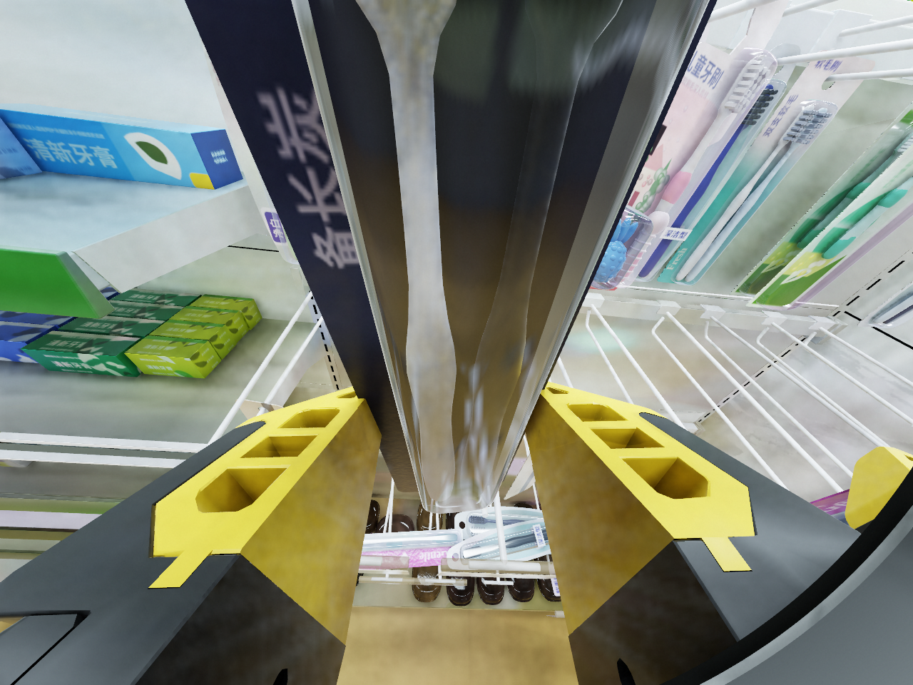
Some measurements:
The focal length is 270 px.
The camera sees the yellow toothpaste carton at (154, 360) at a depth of 35 centimetres.
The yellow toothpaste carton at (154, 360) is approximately 5 centimetres in width.
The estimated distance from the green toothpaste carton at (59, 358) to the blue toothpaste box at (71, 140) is 27 centimetres.
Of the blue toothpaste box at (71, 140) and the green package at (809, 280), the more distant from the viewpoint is the green package.
